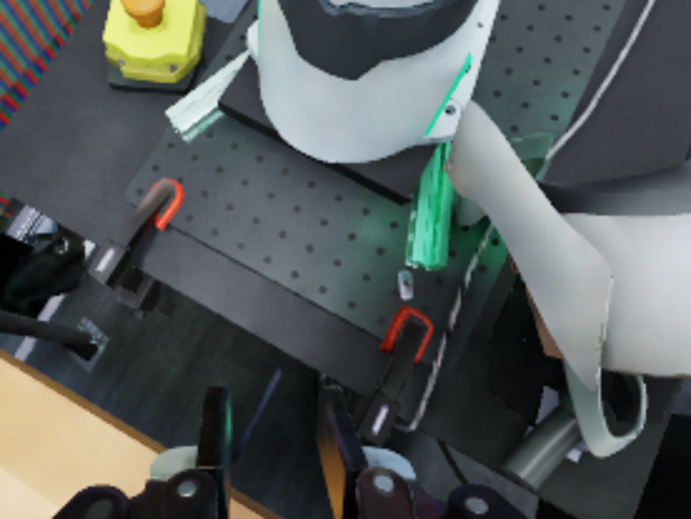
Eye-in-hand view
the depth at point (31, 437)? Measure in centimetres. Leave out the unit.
29.8

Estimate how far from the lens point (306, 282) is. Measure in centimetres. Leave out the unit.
36.6

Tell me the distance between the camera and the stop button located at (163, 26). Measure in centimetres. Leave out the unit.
37.4

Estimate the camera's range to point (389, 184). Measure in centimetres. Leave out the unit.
35.7

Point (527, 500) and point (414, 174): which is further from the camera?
point (527, 500)

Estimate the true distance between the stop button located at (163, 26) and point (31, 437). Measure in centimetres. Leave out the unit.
35.8

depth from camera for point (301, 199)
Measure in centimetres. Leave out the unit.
38.3

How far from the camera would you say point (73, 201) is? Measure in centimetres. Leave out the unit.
36.2

